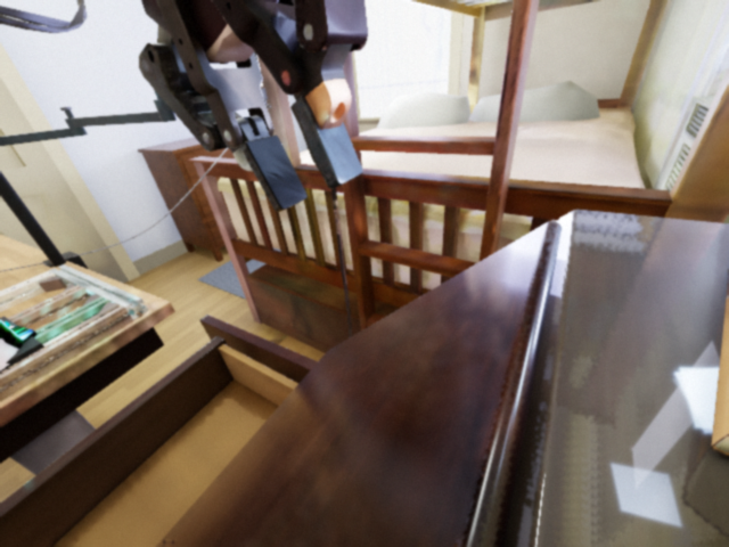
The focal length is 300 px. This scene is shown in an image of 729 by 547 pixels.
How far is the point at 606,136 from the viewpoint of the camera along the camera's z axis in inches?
53.41

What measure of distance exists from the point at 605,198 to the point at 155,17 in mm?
692

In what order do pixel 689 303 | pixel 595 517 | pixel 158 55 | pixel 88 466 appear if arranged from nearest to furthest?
pixel 595 517
pixel 689 303
pixel 158 55
pixel 88 466

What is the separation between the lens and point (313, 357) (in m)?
1.515

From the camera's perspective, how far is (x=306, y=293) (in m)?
1.403

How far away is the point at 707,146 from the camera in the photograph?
470 mm

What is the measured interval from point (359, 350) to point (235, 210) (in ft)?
4.180

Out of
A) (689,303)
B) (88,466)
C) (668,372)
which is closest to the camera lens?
(668,372)

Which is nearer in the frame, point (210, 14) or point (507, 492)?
point (507, 492)

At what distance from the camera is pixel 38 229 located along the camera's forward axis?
90.0cm

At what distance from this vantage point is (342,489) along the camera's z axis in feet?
0.403

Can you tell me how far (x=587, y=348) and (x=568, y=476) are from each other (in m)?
0.049

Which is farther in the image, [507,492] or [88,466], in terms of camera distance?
[88,466]

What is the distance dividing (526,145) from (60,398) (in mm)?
1685

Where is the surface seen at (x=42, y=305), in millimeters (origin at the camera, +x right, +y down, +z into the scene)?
(-747, 75, 703)

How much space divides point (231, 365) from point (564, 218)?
21.05 inches

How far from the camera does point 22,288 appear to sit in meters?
0.789

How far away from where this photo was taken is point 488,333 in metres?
0.138

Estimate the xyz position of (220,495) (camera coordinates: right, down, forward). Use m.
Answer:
(-0.117, 0.180, 0.246)

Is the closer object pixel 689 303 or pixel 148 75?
pixel 689 303

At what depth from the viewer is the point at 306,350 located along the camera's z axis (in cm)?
155.9

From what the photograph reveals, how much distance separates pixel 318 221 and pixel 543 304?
1.028 meters

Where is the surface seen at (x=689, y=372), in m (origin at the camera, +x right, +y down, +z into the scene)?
(0.104, 0.031, 0.097)
